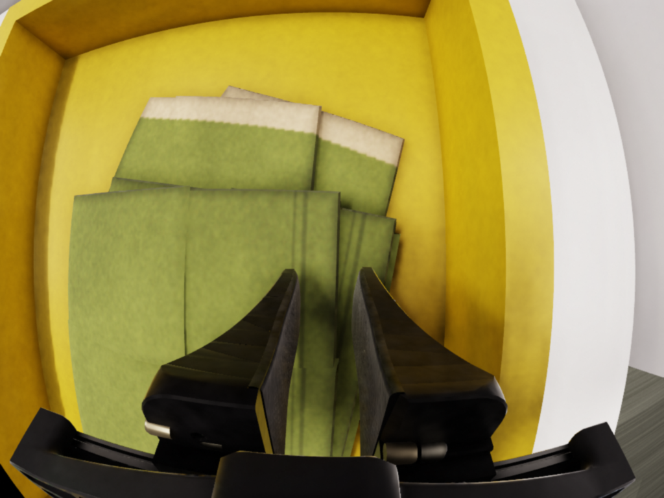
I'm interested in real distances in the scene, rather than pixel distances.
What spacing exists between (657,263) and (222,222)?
11.70 inches

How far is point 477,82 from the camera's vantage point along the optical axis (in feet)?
0.370

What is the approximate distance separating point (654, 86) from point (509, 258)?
0.702ft

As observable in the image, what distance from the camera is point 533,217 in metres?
0.102

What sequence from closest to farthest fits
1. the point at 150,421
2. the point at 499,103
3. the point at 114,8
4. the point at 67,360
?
the point at 150,421
the point at 499,103
the point at 114,8
the point at 67,360

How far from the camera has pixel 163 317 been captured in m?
0.130

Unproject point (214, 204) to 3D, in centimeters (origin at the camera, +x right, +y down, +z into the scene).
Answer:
(-5.0, -1.9, 13.5)

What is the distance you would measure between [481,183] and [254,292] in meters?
0.101

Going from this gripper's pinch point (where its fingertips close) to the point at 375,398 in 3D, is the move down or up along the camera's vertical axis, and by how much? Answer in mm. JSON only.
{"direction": "down", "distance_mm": 17}

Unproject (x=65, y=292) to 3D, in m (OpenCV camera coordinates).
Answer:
(-0.167, 0.027, 0.160)

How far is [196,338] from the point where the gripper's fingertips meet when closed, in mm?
61

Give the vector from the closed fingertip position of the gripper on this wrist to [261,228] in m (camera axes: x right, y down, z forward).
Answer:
(-0.027, -0.024, 0.013)

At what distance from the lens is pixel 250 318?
0.278 feet

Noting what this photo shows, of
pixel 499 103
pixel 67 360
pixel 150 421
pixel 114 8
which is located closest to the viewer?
pixel 150 421

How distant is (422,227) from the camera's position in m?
0.163

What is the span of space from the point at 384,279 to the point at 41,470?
0.137 m

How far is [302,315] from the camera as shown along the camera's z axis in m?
0.135

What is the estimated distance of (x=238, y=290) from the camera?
134 mm

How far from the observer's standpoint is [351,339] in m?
0.140

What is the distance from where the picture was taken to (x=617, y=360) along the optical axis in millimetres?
166

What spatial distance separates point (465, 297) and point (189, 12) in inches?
8.68

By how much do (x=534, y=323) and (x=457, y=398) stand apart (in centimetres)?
7.3

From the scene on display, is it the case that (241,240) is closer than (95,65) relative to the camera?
Yes

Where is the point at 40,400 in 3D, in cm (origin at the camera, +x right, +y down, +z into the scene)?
(-20.0, 10.4, 14.9)

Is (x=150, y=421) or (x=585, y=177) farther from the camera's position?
(x=585, y=177)

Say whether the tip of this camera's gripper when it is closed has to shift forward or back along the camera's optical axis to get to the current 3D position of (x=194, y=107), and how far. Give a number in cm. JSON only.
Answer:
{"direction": "forward", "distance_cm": 3.3}

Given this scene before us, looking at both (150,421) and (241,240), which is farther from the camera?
(241,240)
